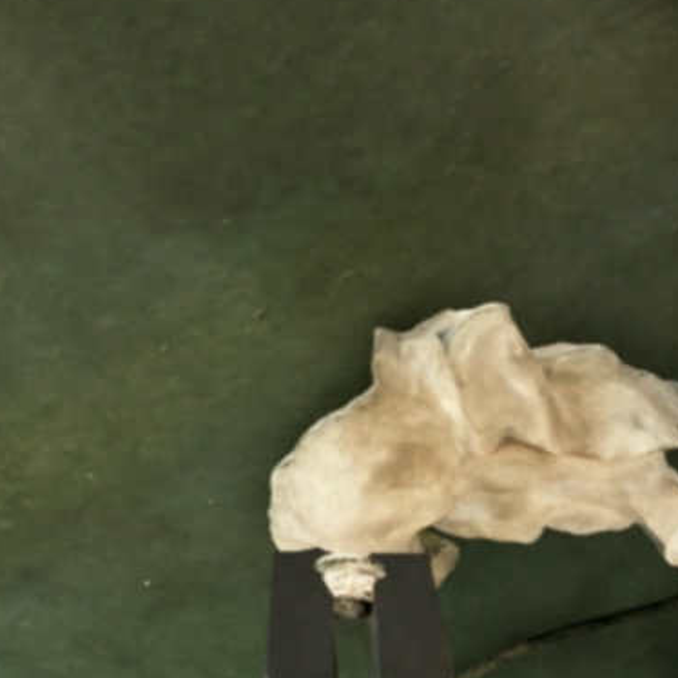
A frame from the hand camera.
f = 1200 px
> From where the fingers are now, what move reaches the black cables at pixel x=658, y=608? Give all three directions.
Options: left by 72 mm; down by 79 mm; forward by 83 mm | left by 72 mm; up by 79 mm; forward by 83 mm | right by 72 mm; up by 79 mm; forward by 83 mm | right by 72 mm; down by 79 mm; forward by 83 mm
right by 72 mm; down by 79 mm; forward by 83 mm
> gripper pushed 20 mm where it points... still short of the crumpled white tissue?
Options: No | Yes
Yes
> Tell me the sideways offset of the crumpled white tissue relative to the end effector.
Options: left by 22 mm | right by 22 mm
right by 22 mm
